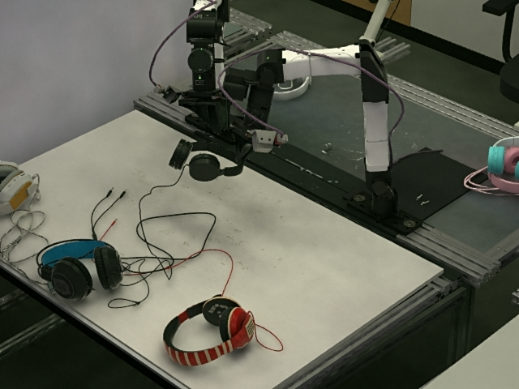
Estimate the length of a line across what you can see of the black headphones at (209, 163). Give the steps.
True span ≈ 15.8 cm
Endpoints: (175, 148), (236, 175)
Span in pixels = √((236 - 175)² + (175 - 148)²) = 67 px
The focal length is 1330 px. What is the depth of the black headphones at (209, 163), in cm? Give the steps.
Distance = focal length · true span / span in pixels = 1330 · 15.8 / 67 = 313.6 cm
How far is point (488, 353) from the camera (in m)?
2.879
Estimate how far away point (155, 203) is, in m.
3.380
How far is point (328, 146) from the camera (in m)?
3.606
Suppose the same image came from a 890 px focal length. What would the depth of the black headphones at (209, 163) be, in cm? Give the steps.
Distance = focal length · true span / span in pixels = 890 · 15.8 / 67 = 209.9 cm
